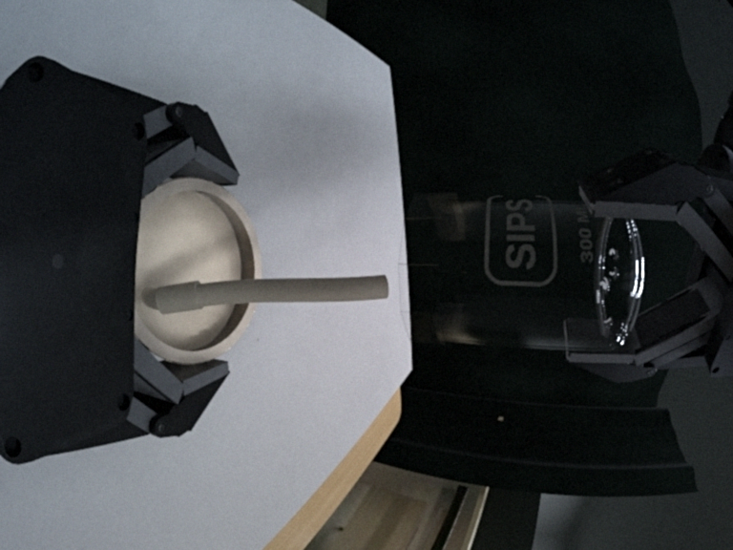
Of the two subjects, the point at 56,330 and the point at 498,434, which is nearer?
the point at 56,330

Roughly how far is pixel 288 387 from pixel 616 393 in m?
1.73

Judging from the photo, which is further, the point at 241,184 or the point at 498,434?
the point at 498,434

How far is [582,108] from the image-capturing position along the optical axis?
3.067 feet

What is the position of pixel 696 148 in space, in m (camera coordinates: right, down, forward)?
(1.301, -0.499, 0.736)

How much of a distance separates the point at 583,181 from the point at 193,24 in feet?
0.80

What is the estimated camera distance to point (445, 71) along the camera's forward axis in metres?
1.18

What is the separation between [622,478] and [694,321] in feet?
4.01

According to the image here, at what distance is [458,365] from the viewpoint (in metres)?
1.60

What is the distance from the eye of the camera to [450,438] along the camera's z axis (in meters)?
1.23

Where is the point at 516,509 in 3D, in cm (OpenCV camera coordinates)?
(66.6, 103.9, 107.4)

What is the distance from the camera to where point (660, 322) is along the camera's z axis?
116 mm

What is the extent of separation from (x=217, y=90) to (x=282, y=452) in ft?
0.95

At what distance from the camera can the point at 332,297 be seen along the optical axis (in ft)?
0.38

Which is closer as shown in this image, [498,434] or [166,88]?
[166,88]

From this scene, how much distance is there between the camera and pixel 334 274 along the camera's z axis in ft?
1.04

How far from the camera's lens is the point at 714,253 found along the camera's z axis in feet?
0.26
